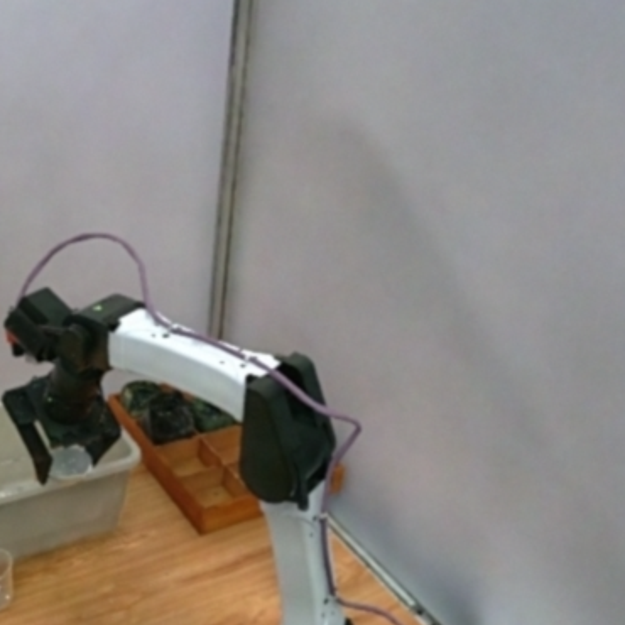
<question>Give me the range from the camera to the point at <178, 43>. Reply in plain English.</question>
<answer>Looks like 1.41 m.</answer>
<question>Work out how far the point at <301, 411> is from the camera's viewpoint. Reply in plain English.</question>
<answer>Depth: 0.91 m.</answer>
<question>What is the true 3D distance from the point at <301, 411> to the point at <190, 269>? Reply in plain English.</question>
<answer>Just about 0.75 m.</answer>
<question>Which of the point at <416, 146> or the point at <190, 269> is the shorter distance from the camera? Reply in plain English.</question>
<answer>The point at <416, 146>, by the look of it.</answer>
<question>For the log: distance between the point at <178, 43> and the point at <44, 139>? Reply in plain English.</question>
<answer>Estimated: 0.26 m.</answer>
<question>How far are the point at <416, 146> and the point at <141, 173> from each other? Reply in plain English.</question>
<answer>Roughly 0.50 m.</answer>
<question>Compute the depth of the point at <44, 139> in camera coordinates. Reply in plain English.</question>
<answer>Roughly 1.34 m.</answer>
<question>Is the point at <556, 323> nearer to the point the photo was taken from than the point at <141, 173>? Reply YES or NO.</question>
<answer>YES</answer>
